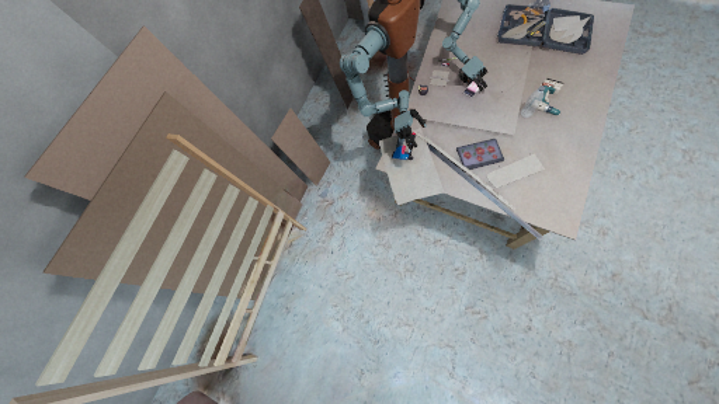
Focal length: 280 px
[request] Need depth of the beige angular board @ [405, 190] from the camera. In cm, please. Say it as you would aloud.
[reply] One hundred seventy-five centimetres.
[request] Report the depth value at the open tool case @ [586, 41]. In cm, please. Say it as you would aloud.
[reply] One hundred eighty-five centimetres.
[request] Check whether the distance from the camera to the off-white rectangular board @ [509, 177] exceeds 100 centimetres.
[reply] Yep.
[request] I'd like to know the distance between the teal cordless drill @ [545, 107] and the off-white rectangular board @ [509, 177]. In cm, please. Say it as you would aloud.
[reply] Fifty-two centimetres.
